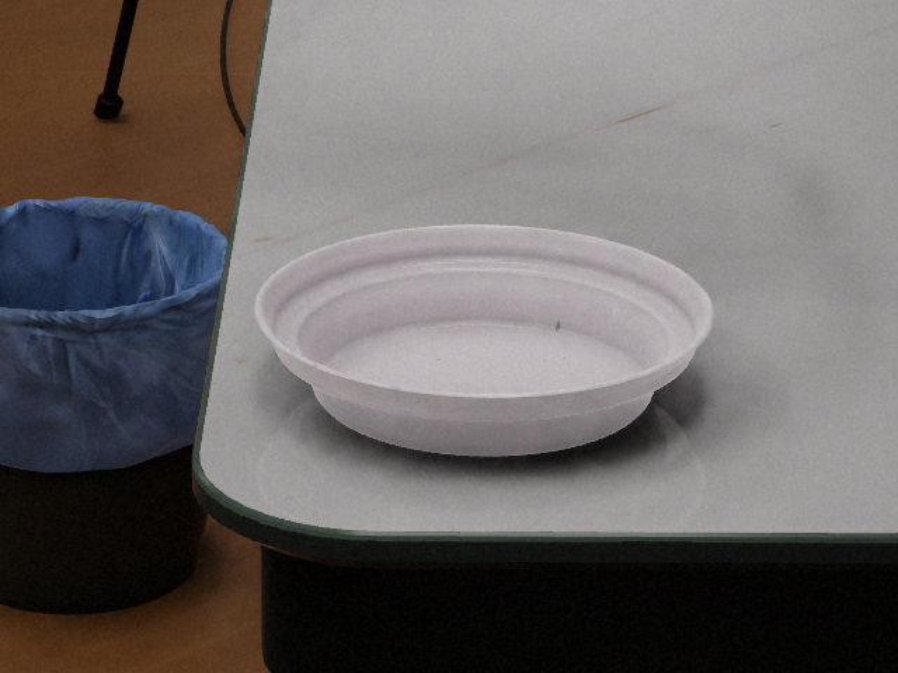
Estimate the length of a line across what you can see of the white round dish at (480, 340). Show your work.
True size: about 8.7 cm
Edge pixels: (271, 340), (704, 340)
Size in pixels = 704 - 271 = 433 px
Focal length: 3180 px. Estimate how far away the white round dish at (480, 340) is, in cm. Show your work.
Depth = focal length * true size / size in pixels = 3180 * 8.7 / 433 = 63.9 cm
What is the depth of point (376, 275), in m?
0.670
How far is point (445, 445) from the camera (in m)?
0.612
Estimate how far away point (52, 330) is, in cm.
206.8
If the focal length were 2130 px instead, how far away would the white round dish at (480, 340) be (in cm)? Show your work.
Depth = focal length * true size / size in pixels = 2130 * 8.7 / 433 = 42.8 cm
